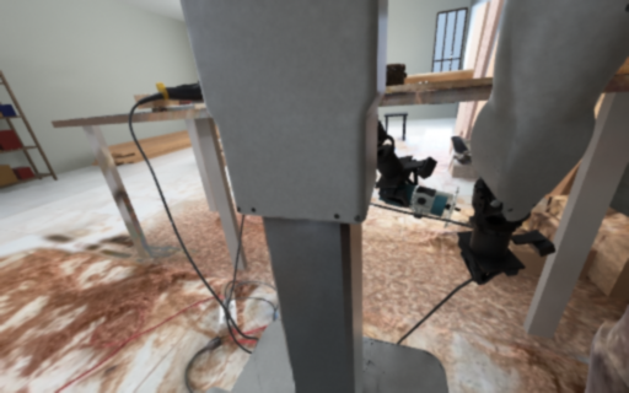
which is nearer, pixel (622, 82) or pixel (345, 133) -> pixel (345, 133)
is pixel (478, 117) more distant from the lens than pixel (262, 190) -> yes
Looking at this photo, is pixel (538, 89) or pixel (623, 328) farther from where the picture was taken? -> pixel (623, 328)
